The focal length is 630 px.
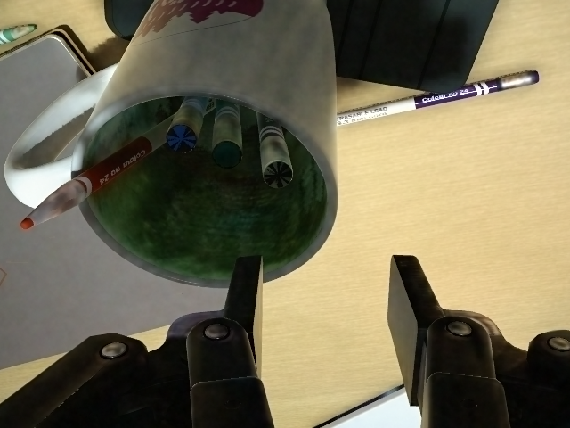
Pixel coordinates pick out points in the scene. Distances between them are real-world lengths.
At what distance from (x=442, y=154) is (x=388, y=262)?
101mm

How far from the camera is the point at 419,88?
0.340m

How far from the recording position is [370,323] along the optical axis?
0.502 metres

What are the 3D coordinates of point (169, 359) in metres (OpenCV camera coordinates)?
(-0.023, 0.029, 0.125)

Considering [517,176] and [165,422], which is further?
[517,176]

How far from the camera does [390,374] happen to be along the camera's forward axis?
549 mm

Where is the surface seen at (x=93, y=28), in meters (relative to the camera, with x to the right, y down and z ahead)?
(-0.103, -0.100, 0.343)

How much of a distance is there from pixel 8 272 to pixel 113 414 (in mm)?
380

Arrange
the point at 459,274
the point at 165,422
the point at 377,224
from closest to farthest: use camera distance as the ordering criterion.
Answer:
the point at 165,422, the point at 377,224, the point at 459,274

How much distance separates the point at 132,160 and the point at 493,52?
21.6 cm

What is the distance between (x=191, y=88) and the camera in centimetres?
17.4

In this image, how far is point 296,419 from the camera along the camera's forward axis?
2.006 ft

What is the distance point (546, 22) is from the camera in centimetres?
32.3

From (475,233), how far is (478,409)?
348 mm

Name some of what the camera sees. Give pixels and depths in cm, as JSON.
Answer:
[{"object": "black white pencil", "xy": [272, 170], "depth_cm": 15.1}, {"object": "green writing utensil", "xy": [223, 154], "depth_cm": 14.8}, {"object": "red pencil", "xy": [68, 199], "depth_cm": 18.5}, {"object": "blue writing utensil", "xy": [182, 133], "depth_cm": 14.9}, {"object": "purple white pencil", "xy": [379, 110], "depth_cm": 35.8}]

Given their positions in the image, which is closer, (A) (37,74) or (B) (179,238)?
(B) (179,238)

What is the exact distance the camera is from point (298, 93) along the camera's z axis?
0.632 feet

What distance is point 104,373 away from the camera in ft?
0.372
